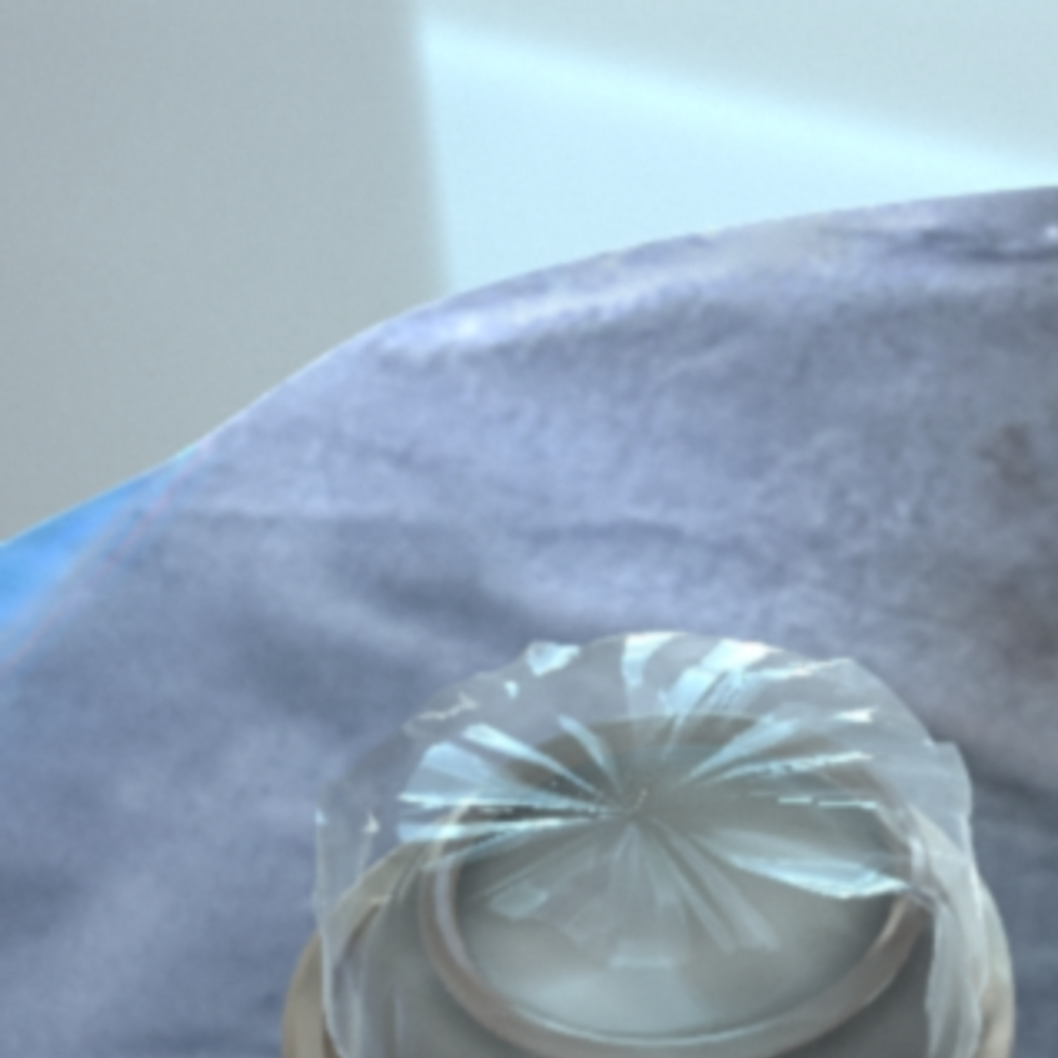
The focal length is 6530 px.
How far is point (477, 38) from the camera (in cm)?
311.8
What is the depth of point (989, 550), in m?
1.93
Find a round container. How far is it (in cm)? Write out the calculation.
Location: (710, 959)
Edge pixels: (292, 981), (1010, 981)
Size in pixels = 1010 - 292 = 718 px
Real size ~ 18.4 cm
Distance from the camera = focal length * real size / size in pixels = 6530 * 18.4 / 718 = 167.3 cm
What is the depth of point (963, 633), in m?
1.90
